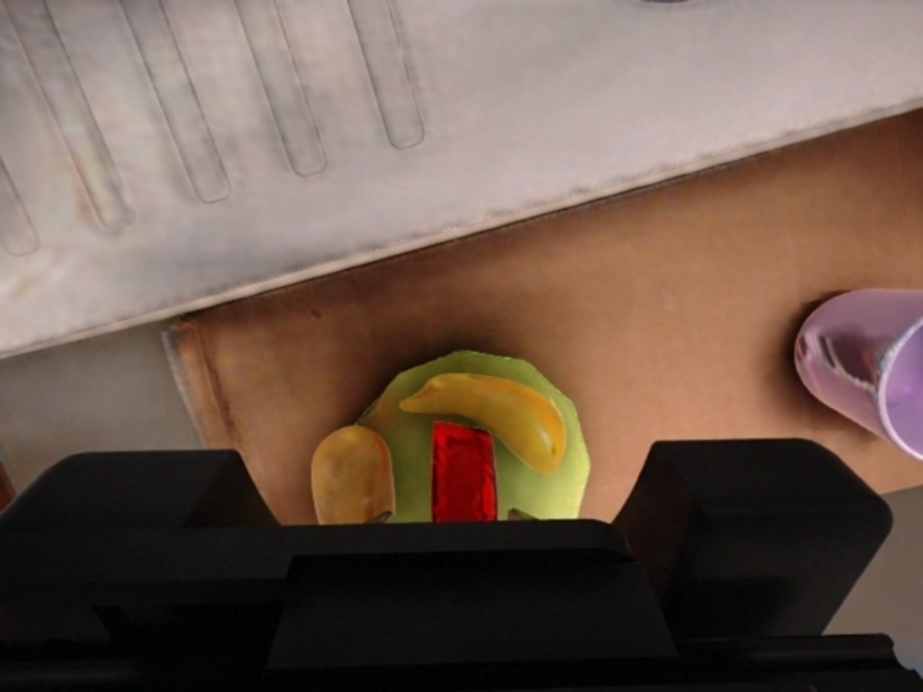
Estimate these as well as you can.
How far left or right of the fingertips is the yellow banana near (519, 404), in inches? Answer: 1.0 in right, more or less.
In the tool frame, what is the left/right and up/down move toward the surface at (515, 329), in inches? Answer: It's 1.0 in right and 1.7 in up.
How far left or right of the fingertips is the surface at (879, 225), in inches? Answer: 6.3 in right, more or less.
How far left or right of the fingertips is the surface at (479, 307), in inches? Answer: 0.5 in right, more or less.
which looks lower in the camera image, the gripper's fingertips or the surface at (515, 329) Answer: The gripper's fingertips are lower in the camera image.
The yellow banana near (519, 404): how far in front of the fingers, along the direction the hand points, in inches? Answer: 1.0 in more.
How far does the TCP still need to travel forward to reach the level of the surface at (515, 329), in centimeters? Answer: 5.5 cm.
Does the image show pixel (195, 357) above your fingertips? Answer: Yes.
